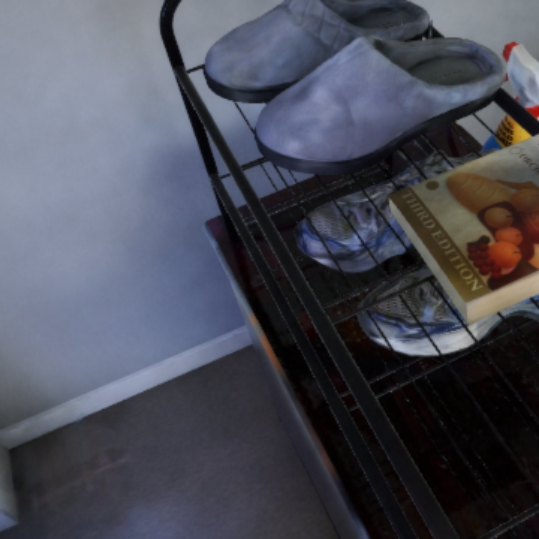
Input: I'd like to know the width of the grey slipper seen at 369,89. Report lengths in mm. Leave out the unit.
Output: 109
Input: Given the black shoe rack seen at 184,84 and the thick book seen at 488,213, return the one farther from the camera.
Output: black shoe rack
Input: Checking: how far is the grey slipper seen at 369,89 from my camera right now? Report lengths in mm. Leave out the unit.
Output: 539
